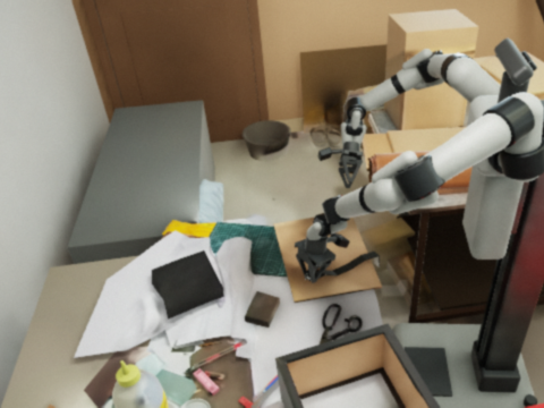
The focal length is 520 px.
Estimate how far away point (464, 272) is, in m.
2.266
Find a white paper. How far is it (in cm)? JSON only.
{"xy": [238, 275], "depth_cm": 147.5}
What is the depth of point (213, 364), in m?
1.269
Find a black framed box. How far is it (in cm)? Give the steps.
Pixel: (362, 351)
Edge pixels: (276, 365), (413, 365)
Apparent span = 413 - 276 = 137 px
True span ≈ 28.6 cm
Depth = focal length · true span / apparent span = 520 · 28.6 / 137 = 108.6 cm
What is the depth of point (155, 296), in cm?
141.9
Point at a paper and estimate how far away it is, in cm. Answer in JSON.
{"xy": [145, 317], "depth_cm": 136.3}
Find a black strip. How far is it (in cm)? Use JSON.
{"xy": [360, 260], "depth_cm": 152.5}
